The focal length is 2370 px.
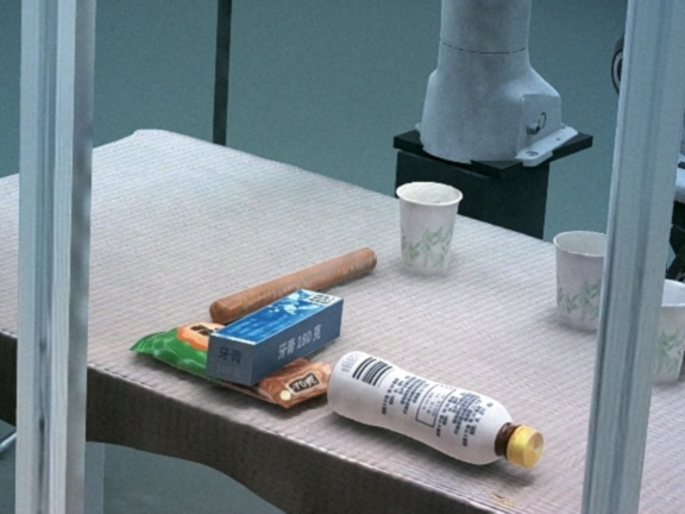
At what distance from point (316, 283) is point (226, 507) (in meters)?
1.07

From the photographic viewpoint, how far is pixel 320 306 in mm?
2384

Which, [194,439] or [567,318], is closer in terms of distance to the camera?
[194,439]

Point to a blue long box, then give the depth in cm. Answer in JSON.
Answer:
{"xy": [295, 317], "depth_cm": 233.7}

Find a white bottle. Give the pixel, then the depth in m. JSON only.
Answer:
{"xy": [432, 412], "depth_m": 2.160}

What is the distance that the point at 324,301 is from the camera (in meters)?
2.40

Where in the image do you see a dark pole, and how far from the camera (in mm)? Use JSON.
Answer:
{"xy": [220, 36], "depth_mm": 3723}

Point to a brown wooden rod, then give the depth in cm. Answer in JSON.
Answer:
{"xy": [341, 271], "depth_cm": 256.2}

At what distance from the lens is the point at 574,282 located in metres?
2.47

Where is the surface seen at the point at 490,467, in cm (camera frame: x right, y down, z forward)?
(13.5, 19.2, 216.8)

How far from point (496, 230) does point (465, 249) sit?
79 mm

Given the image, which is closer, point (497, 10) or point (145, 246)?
point (145, 246)

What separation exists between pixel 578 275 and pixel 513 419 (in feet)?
0.82

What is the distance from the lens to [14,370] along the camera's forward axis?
2399mm

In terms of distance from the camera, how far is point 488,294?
2.57 metres

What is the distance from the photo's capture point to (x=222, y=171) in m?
2.90

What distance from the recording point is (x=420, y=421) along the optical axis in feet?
7.11

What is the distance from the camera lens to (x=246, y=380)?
2.24 metres

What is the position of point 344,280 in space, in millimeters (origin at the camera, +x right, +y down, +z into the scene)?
(2, 25, 2585)

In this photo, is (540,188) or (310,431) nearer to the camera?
(310,431)

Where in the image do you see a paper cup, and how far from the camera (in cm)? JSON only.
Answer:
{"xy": [422, 258], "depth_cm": 259.8}

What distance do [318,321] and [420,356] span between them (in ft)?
0.37
